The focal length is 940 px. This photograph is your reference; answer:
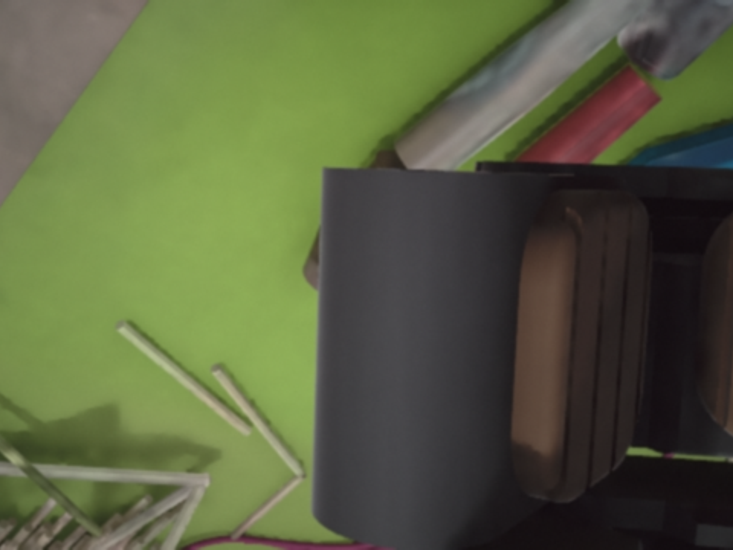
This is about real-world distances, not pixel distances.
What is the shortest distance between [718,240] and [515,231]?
23 millimetres

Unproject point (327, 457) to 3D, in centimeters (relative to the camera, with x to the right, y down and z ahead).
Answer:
(-0.2, 1.0, 5.1)

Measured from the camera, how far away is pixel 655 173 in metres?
0.069

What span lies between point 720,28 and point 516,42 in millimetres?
50

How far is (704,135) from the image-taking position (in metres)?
0.271

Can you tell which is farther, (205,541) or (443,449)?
(205,541)

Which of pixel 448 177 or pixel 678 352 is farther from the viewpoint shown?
pixel 678 352

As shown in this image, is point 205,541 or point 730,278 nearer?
point 730,278

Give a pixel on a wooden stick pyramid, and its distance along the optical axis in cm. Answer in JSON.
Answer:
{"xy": [179, 478], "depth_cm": 32.6}

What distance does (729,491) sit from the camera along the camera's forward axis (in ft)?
0.240

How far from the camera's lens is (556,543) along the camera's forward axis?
6.2 cm

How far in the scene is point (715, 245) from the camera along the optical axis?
6.6cm

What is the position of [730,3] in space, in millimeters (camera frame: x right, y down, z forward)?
(87, -65, 229)

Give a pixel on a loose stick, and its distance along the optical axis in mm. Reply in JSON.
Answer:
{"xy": [231, 384], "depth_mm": 308}

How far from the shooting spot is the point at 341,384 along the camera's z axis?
49 millimetres

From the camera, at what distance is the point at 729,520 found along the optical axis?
6.8 centimetres

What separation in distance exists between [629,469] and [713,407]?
13 millimetres

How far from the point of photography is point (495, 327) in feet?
0.159

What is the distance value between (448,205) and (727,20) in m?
0.213
